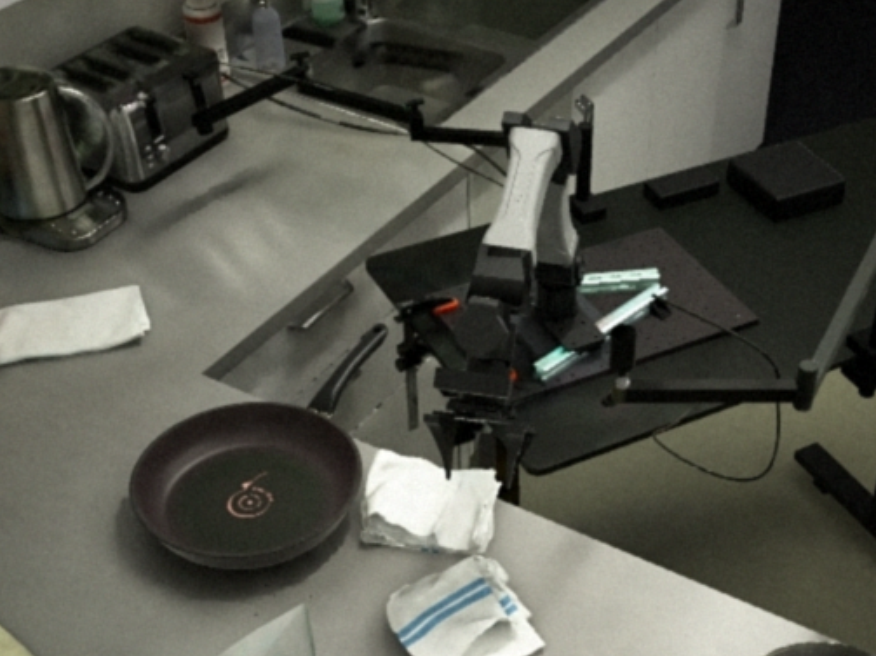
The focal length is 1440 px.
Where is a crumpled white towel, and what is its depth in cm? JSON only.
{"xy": [488, 622], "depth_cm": 181.6}
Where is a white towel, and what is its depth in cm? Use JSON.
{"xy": [446, 507], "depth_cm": 200.6}
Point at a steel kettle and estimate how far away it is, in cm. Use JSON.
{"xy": [39, 185], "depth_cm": 242.7}
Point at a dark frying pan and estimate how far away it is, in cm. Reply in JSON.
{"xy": [241, 472], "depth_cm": 205.6}
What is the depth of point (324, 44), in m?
3.08
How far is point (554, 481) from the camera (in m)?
3.43
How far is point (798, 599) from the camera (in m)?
3.18
